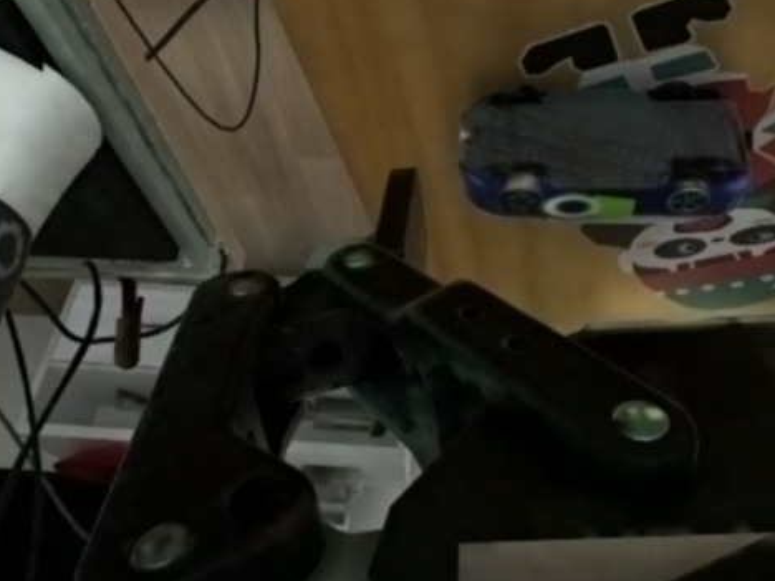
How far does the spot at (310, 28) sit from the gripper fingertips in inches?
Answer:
about 3.0 in
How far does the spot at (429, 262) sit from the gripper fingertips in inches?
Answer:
about 4.0 in
